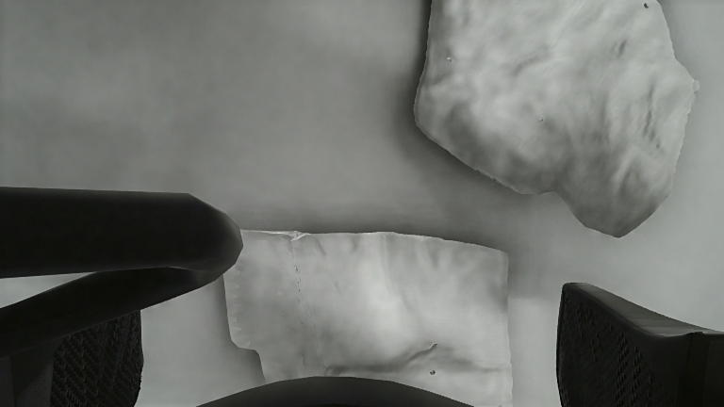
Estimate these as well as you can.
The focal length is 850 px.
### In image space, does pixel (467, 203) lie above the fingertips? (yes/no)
Yes.

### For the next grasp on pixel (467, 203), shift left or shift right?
Right, as far as I can tell.

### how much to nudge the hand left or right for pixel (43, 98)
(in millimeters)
Just about 63 mm to the left.

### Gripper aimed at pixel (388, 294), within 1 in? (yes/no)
Yes.

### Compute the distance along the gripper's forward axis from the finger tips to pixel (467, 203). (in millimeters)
That'd be 13 mm.

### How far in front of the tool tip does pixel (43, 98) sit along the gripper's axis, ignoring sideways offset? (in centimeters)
0.5 cm or so.

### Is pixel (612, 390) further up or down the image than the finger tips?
Pixel (612, 390) is further down in the image.

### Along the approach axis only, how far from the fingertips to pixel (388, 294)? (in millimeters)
About 13 mm along the axis.

